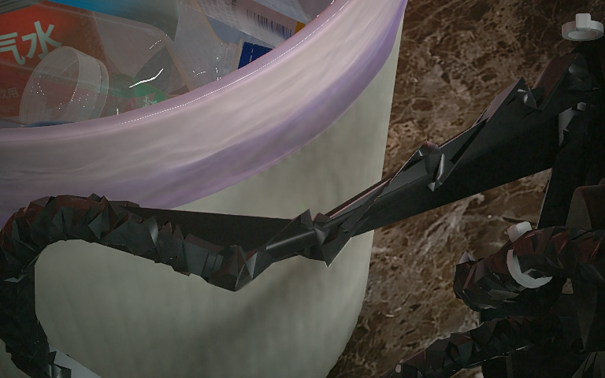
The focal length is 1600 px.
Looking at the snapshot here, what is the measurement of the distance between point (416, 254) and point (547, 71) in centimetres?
34.8

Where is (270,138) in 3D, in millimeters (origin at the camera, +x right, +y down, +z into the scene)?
(-10, -16, 509)

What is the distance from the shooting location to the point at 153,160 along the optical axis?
48.5 cm

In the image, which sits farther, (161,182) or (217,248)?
(161,182)

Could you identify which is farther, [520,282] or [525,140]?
[525,140]

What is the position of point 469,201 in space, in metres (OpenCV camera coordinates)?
(0.083, 0.007, 0.798)

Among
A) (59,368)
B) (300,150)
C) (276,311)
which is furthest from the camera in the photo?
(276,311)

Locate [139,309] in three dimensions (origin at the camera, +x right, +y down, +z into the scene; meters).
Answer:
(-0.058, 0.043, 0.574)

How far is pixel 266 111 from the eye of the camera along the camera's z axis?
0.49 meters

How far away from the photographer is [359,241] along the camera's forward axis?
0.67 meters

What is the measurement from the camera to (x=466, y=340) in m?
0.47

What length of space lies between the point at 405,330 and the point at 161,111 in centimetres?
32.1

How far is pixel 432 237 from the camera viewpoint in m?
0.79

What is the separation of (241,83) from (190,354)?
178 mm

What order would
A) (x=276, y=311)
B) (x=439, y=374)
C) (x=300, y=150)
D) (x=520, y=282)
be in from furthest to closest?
(x=276, y=311), (x=300, y=150), (x=439, y=374), (x=520, y=282)

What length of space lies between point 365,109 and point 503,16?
1.026ft

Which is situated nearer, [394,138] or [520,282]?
[520,282]

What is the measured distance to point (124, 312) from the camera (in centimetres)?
57.4

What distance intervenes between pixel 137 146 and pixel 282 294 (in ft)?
0.52

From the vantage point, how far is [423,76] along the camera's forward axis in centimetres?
84.1

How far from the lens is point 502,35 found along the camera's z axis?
854mm

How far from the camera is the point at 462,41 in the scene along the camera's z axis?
0.85 meters

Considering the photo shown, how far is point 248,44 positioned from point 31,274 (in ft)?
0.70
